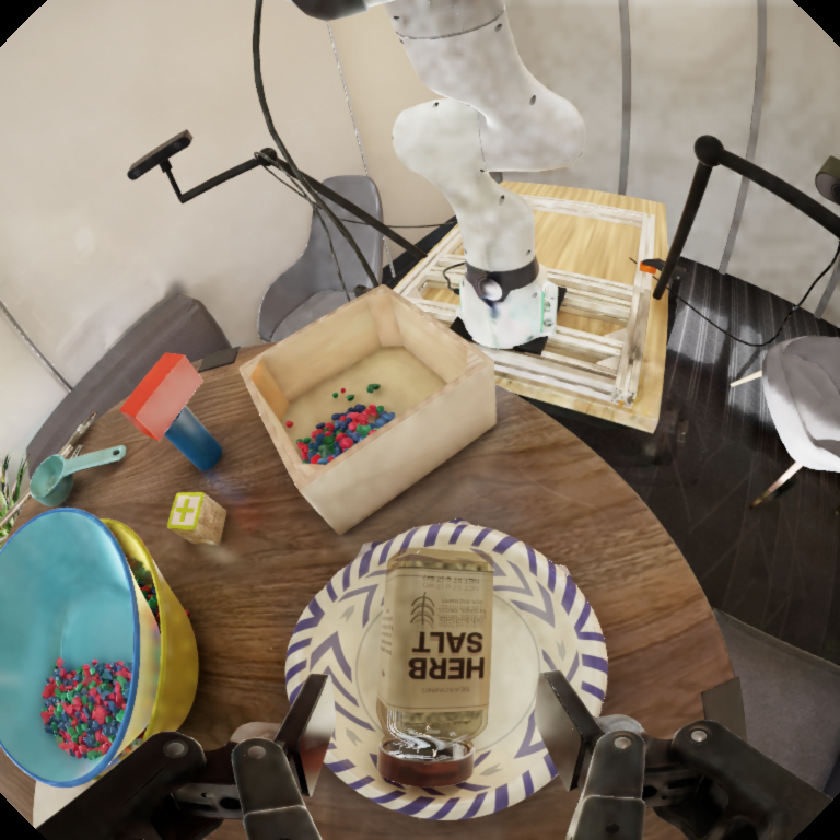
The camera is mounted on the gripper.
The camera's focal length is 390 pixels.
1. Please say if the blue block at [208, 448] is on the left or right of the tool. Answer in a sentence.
To line up with the blue block at [208, 448], the gripper must shift left.
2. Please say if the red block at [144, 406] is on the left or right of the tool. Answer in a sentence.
To line up with the red block at [144, 406], the gripper must shift left.
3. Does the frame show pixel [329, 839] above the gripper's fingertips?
No.
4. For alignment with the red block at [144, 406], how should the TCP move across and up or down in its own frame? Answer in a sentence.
To line the gripper up with the red block at [144, 406] in its own frame, it should move 0.196 m left and 0.109 m up.
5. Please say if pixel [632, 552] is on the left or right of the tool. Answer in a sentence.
To line up with pixel [632, 552], the gripper must shift right.
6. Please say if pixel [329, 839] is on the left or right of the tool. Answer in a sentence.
To line up with pixel [329, 839], the gripper must shift left.
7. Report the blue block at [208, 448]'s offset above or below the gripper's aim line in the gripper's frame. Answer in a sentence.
The TCP, moving up or down in the end effector's frame to center on the blue block at [208, 448], needs to go 0.081 m up.
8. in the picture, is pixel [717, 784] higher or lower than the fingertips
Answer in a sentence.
In the picture, pixel [717, 784] appears lower than the fingertips.
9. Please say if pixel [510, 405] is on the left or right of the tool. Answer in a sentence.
To line up with pixel [510, 405], the gripper must shift right.
